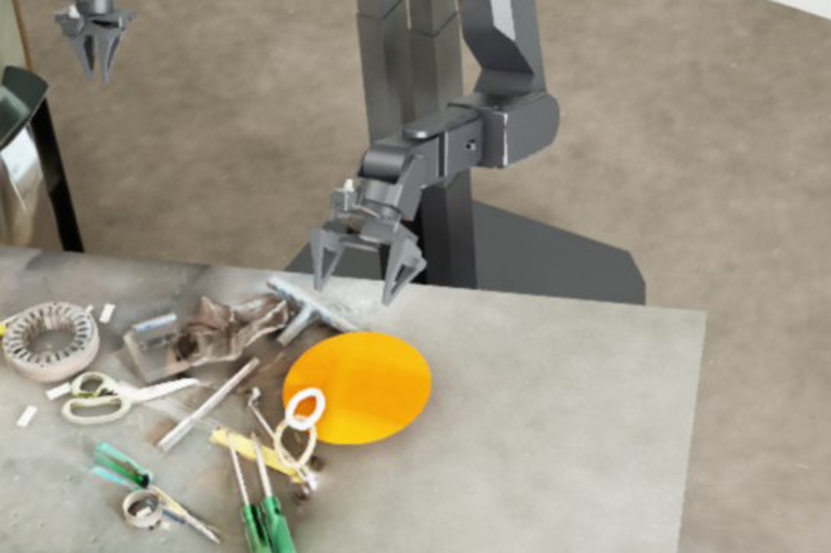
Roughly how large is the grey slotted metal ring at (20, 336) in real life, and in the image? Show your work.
True size ≈ 12.9 cm
Edge pixels: (4, 353), (96, 330)
Apparent size = sqrt((96 - 4)^2 + (353 - 330)^2) = 95 px
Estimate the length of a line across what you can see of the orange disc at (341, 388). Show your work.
True size ≈ 19.7 cm
Edge pixels: (283, 388), (430, 388)
Apparent size = 430 - 283 = 147 px
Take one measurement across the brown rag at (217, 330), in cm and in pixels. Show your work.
True size ≈ 13.3 cm
Edge pixels: (181, 332), (275, 329)
Apparent size = sqrt((275 - 181)^2 + (332 - 329)^2) = 94 px
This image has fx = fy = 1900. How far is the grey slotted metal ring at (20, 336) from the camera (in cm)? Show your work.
Distance = focal length * true size / apparent size = 1900 * 12.9 / 95 = 258.0 cm
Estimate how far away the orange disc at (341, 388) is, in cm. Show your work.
Distance = focal length * true size / apparent size = 1900 * 19.7 / 147 = 254.6 cm
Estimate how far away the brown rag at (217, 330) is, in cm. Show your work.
Distance = focal length * true size / apparent size = 1900 * 13.3 / 94 = 268.8 cm
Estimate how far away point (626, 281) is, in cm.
339.0
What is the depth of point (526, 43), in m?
2.629
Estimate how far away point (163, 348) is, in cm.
261.1
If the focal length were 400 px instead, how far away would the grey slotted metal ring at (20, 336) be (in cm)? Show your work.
Distance = focal length * true size / apparent size = 400 * 12.9 / 95 = 54.3 cm
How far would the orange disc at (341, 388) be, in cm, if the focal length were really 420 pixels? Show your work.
Distance = focal length * true size / apparent size = 420 * 19.7 / 147 = 56.3 cm
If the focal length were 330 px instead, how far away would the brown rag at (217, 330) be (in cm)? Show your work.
Distance = focal length * true size / apparent size = 330 * 13.3 / 94 = 46.7 cm
